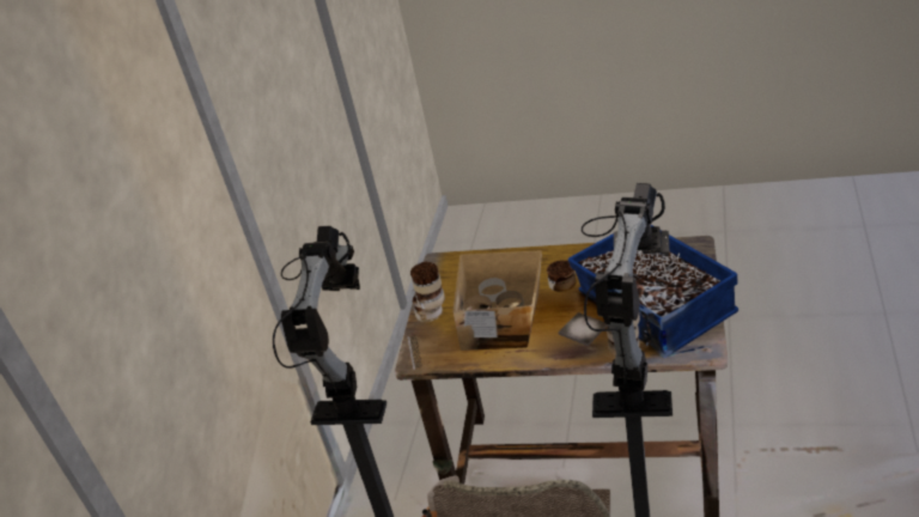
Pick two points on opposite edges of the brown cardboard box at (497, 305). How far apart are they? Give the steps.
Actual span ≈ 31.0 cm
Opposite edges: (497, 252), (497, 349)
Span in pixels = 349 - 252 = 97 px
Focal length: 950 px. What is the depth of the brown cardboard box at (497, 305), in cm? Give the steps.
Distance = focal length · actual span / span in pixels = 950 · 31.0 / 97 = 303.6 cm
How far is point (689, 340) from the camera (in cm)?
271.4
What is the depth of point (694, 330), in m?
2.721
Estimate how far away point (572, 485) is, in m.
2.222
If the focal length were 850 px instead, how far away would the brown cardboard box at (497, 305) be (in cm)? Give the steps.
Distance = focal length · actual span / span in pixels = 850 · 31.0 / 97 = 271.6 cm
